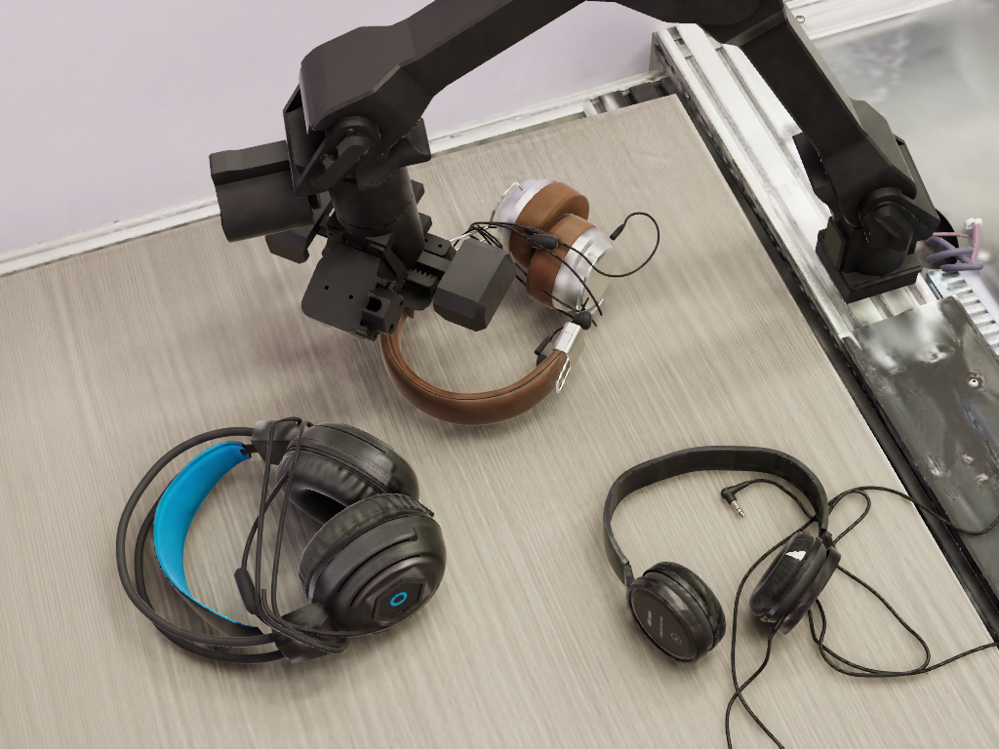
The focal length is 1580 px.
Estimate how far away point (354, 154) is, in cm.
100.9
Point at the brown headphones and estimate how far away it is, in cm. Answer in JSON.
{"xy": [565, 272], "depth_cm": 120.1}
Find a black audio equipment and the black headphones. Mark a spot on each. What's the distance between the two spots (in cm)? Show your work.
Black audio equipment: pixel (732, 490), depth ≈ 116.9 cm
Black headphones: pixel (369, 523), depth ≈ 105.4 cm
Offset across the image ≈ 25.9 cm
Depth offset = 116.9 - 105.4 = 11.5 cm
Distance = √(offset across the image² + depth offset²) = √(25.9² + 11.5²) = 28.3 cm
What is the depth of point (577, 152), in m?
1.37
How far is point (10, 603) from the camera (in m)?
1.14
